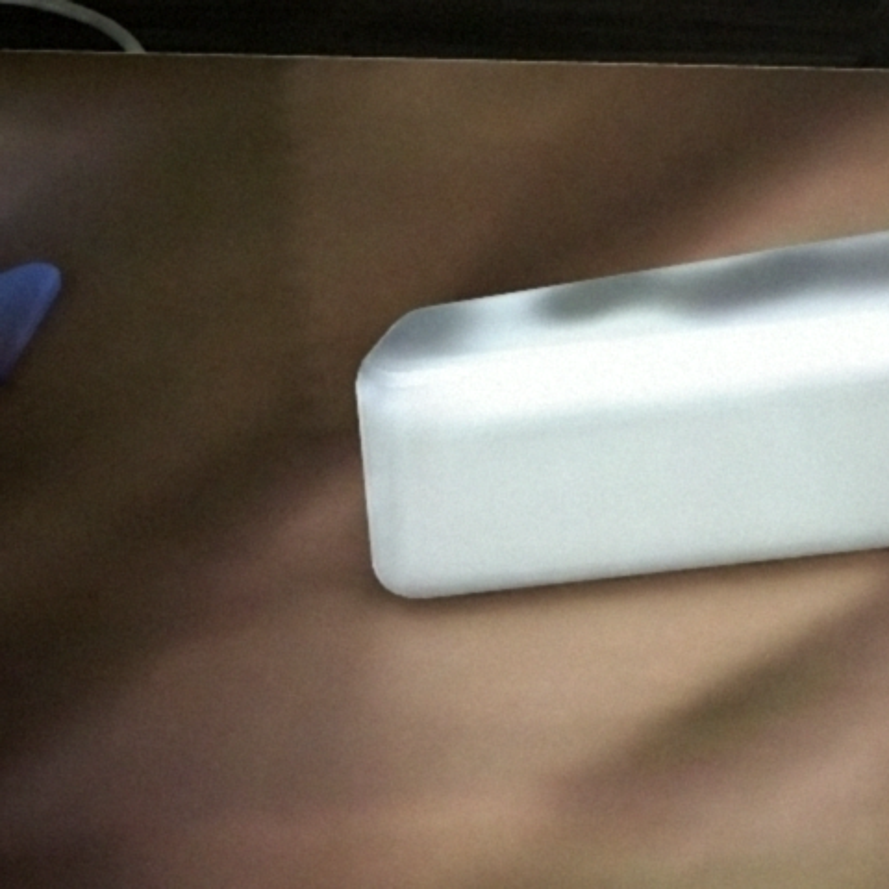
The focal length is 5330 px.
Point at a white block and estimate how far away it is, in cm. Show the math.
Location: (771, 417)
Edge pixels: (704, 261), (753, 561)
Apparent size = √((753 − 704)² + (561 − 261)²) = 304 px
True size ≈ 3.3 cm
Depth = focal length × true size ÷ apparent size = 5330 × 3.3 ÷ 304 = 57.9 cm
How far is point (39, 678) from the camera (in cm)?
55.9
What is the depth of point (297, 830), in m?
0.530
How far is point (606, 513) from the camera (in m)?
0.565
